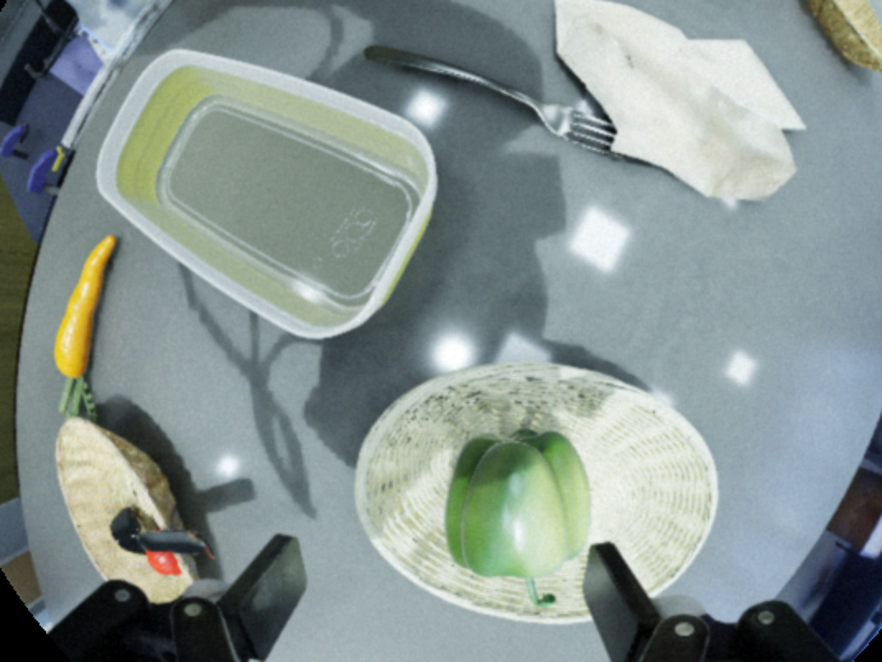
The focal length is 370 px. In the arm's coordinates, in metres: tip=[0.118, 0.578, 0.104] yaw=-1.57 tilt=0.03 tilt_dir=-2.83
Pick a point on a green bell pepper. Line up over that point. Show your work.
Green bell pepper: pixel (497, 486)
Going straight down, the gripper lands at: (450, 428)
Error right in the picture ≈ 0.023 m
Error up in the picture ≈ -0.007 m
Picture right, in the arm's axes = (cos(yaw), sin(yaw)) = (cos(-1.57), sin(-1.57)) = (0.001, -1.000)
Picture up, in the arm's axes = (-sin(yaw), cos(yaw)) = (1.000, 0.001)
Move = error right × picture right + error up × picture up = 0.023 × (0.001, -1.000) + (-0.007) × (1.000, 0.001) = (-0.007, -0.023) m
New position = tip + move = (0.118, 0.578) + (-0.007, -0.023) = (0.111, 0.555) m
Distance to move = √((-0.007)² + (-0.023)²) = 0.024 m
Lined up before the move (within 0.02 m)? 0.024 ≥ 0.02, so no
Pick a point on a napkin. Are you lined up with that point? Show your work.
Napkin: pixel (724, 101)
Going straight down, the gripper lands at: (450, 428)
Error right in the picture ≈ 0.206 m
Error up in the picture ≈ 0.229 m
Picture right, in the arm's axes = (cos(yaw), sin(yaw)) = (cos(-1.57), sin(-1.57)) = (0.001, -1.000)
Picture up, in the arm's axes = (-sin(yaw), cos(yaw)) = (1.000, 0.001)
Move = error right × picture right + error up × picture up = 0.206 × (0.001, -1.000) + 0.229 × (1.000, 0.001) = (0.229, -0.206) m
New position = tip + move = (0.118, 0.578) + (0.229, -0.206) = (0.347, 0.372) m
Distance to move = √(0.229² + (-0.206)²) = 0.308 m
Lined up (within 0.02 m)? 0.308 ≥ 0.02, so no
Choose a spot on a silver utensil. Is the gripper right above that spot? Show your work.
Silver utensil: pixel (553, 114)
Going straight down, the gripper lands at: (450, 428)
Error right in the picture ≈ 0.068 m
Error up in the picture ≈ 0.203 m
Picture right, in the arm's axes = (cos(yaw), sin(yaw)) = (cos(-1.57), sin(-1.57)) = (0.001, -1.000)
Picture up, in the arm's axes = (-sin(yaw), cos(yaw)) = (1.000, 0.001)
Move = error right × picture right + error up × picture up = 0.068 × (0.001, -1.000) + 0.203 × (1.000, 0.001) = (0.203, -0.068) m
New position = tip + move = (0.118, 0.578) + (0.203, -0.068) = (0.321, 0.510) m
Distance to move = √(0.203² + (-0.068)²) = 0.214 m
Lined up (within 0.02 m)? 0.214 ≥ 0.02, so no
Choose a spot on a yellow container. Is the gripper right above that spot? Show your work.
Yellow container: pixel (324, 257)
Going straight down, the gripper lands at: (450, 428)
Error right in the picture ≈ -0.079 m
Error up in the picture ≈ 0.106 m
Picture right, in the arm's axes = (cos(yaw), sin(yaw)) = (cos(-1.57), sin(-1.57)) = (0.001, -1.000)
Picture up, in the arm's axes = (-sin(yaw), cos(yaw)) = (1.000, 0.001)
Move = error right × picture right + error up × picture up = -0.079 × (0.001, -1.000) + 0.106 × (1.000, 0.001) = (0.106, 0.079) m
New position = tip + move = (0.118, 0.578) + (0.106, 0.079) = (0.224, 0.657) m
Distance to move = √(0.106² + 0.079²) = 0.132 m
Lined up (within 0.02 m)? 0.132 ≥ 0.02, so no
